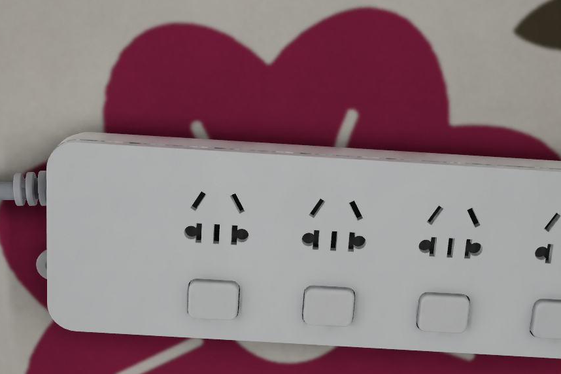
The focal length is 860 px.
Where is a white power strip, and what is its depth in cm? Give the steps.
Position in the image: (321, 282)
Endpoints: (328, 345), (341, 147)
Apparent size = sqrt((341 - 328)**2 + (345 - 147)**2) = 198 px
Real size ~ 7.4 cm
Depth = focal length * real size / apparent size = 860 * 7.4 / 198 = 32.1 cm
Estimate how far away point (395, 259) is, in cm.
30.9
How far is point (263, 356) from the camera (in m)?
0.348
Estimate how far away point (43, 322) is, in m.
0.344
